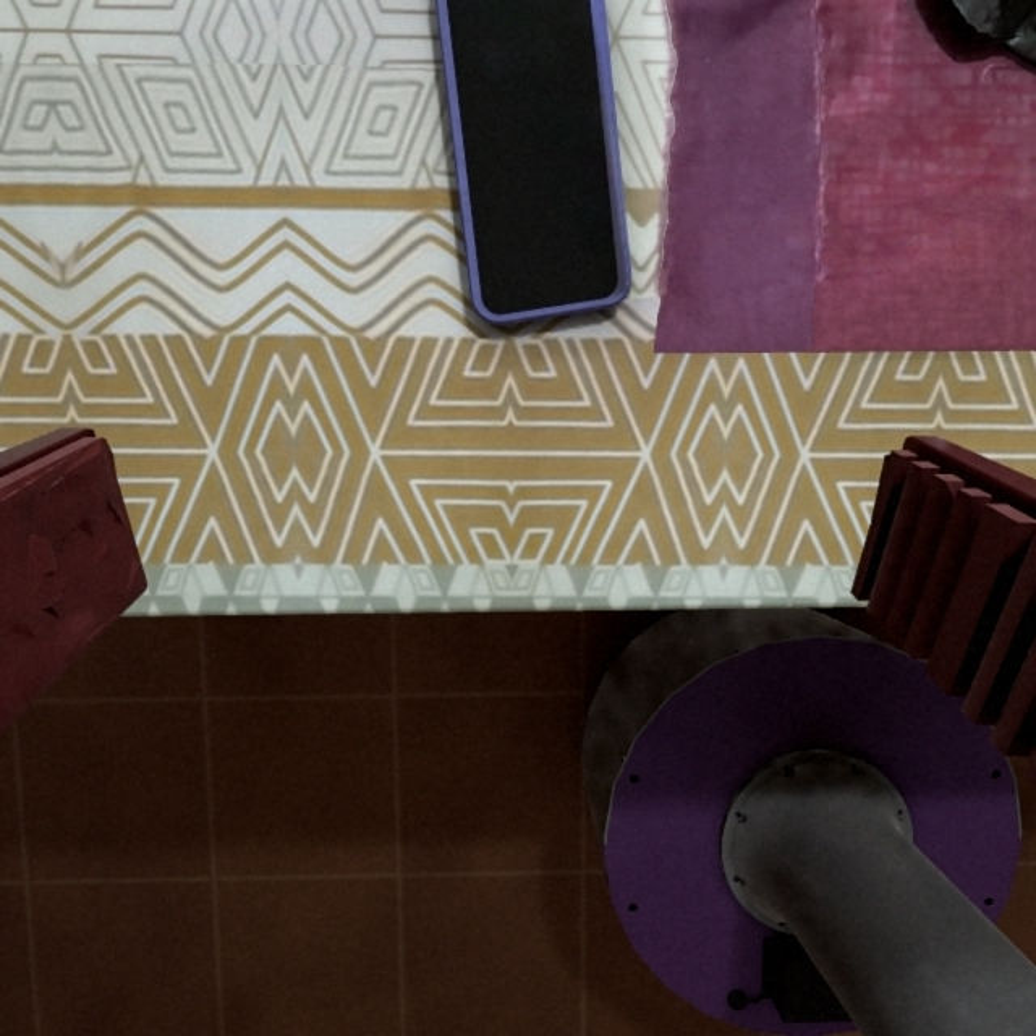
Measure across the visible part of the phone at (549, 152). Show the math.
Real size ≈ 7.7 cm
Edge pixels: (454, 164), (618, 145)
Size in the image = √((618 − 454)² + (164 − 145)²) = 165 px
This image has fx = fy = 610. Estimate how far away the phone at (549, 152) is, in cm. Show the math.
Distance from the camera = focal length × real size / size in the image = 610 × 7.7 / 165 = 28.5 cm
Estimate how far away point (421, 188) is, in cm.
29.5
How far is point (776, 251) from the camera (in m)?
0.300
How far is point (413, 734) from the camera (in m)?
1.107
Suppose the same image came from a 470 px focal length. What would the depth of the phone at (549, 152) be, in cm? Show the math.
Distance from the camera = focal length × real size / size in the image = 470 × 7.7 / 165 = 21.9 cm
